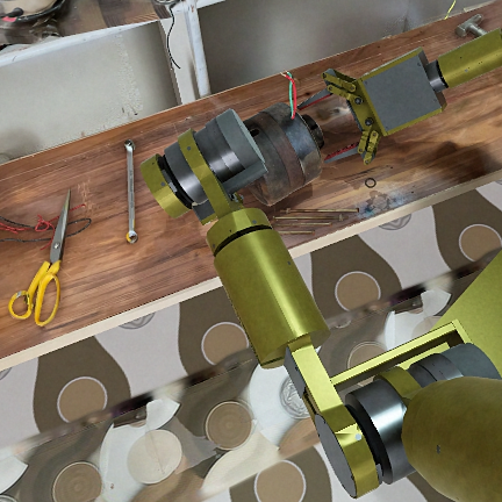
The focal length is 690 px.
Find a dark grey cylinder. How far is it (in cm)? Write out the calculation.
Position in the image: (307, 153)
Edge pixels: (280, 102), (320, 175)
Size in pixels = √((320 - 280)² + (175 - 102)²) = 83 px
True size ≈ 12.2 cm
Distance = focal length · true size / size in pixels = 690 · 12.2 / 83 = 101.4 cm
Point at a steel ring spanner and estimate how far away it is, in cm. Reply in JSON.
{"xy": [129, 179], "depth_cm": 107.2}
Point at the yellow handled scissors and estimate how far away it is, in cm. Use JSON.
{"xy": [57, 255], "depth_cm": 101.8}
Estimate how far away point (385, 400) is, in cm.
53.3
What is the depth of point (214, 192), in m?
0.62
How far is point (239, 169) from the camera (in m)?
0.64
